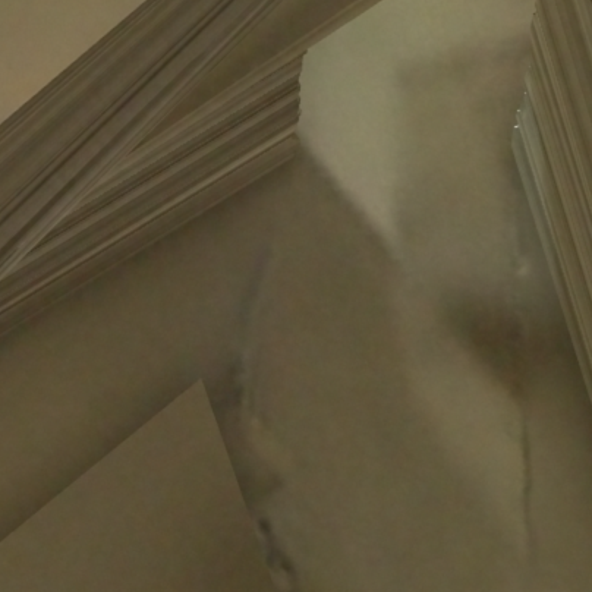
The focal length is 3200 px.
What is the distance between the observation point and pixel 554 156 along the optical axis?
110.7 cm

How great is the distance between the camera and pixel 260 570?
3.502 feet

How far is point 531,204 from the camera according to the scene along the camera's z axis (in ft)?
3.76

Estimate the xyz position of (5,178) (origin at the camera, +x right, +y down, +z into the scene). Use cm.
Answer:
(-8.7, -3.5, 96.2)

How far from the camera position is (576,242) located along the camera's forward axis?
1099mm

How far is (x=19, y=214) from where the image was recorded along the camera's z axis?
97.9 cm

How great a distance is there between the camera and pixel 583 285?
1.10 metres

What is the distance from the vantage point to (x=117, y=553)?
106.8 cm

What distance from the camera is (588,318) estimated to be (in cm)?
110.4

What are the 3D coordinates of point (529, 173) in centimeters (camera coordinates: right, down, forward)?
(8.3, -4.4, 114.3)

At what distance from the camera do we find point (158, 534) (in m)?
1.07

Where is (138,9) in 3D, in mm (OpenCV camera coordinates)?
(-47, -86, 959)
